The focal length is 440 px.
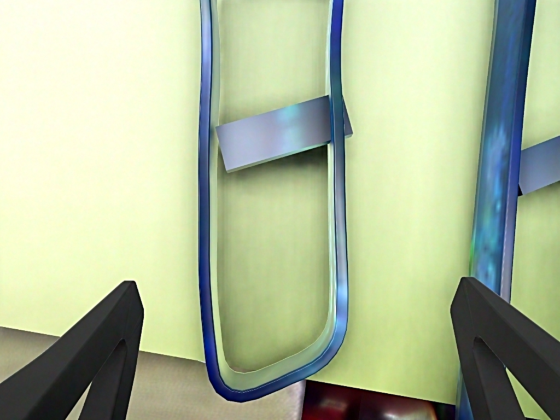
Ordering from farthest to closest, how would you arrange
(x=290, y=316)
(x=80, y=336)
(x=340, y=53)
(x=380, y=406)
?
(x=380, y=406) > (x=290, y=316) > (x=340, y=53) > (x=80, y=336)

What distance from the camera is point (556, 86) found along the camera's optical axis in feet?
0.64

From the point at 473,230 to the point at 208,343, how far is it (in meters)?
0.12

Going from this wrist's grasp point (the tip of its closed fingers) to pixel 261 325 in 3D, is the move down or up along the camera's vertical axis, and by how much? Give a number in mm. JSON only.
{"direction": "down", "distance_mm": 25}

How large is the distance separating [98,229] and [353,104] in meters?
0.12

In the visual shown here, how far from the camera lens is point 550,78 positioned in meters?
0.20

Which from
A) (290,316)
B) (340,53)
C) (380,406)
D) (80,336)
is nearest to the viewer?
(80,336)

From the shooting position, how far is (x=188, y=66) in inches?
7.63

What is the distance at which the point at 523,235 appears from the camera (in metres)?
0.19

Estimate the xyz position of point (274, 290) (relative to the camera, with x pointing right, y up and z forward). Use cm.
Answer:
(-0.2, -3.4, 18.3)

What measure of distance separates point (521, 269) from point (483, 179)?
1.69 inches

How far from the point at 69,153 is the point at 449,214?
0.17 m

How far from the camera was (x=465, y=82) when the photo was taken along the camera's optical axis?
0.19m

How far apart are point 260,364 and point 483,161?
124mm

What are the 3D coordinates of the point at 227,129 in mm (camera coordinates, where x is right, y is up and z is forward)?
(-20, 30, 165)

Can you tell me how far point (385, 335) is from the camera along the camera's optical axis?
18.2 cm

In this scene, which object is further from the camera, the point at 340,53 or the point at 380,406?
the point at 380,406

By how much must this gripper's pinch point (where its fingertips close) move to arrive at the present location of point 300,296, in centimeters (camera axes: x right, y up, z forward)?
(0.4, -1.3, 6.4)

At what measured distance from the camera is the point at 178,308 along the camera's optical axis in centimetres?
18.2

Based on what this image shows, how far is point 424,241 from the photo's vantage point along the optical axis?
18.6 cm

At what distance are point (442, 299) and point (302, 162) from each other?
0.08 metres

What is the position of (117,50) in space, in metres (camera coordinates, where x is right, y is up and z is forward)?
(-0.072, 0.071, 0.194)

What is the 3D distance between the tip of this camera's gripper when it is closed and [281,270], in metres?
0.07

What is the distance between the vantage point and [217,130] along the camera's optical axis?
0.16 m

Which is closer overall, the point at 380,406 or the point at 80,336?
the point at 80,336

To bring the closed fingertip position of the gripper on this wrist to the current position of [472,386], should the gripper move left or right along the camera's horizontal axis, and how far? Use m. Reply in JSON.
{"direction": "right", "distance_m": 0.043}

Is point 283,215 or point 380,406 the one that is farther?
point 380,406
